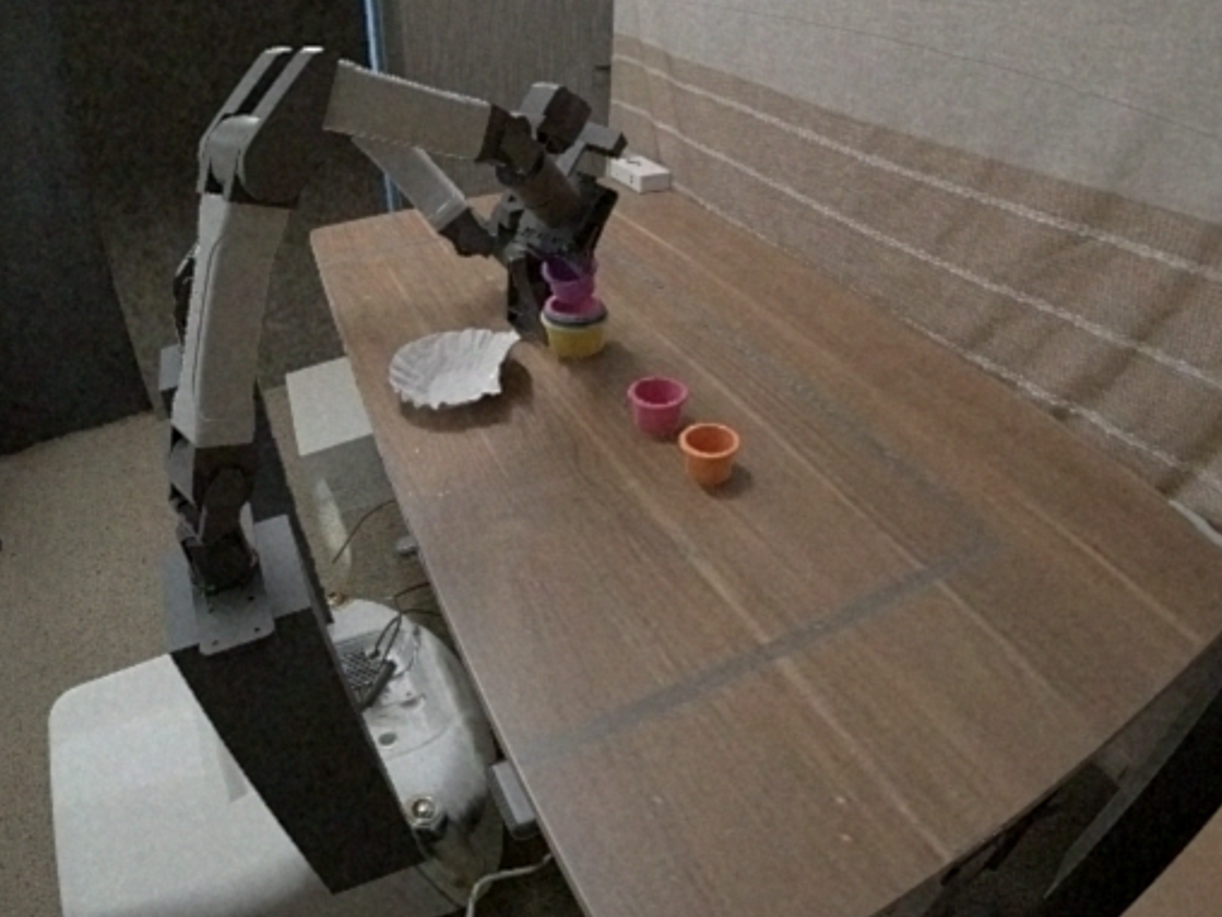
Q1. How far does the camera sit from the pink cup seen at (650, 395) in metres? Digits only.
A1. 0.877

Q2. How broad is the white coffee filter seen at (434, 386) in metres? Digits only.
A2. 0.137

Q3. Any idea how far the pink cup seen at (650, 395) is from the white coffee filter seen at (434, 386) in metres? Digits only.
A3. 0.267

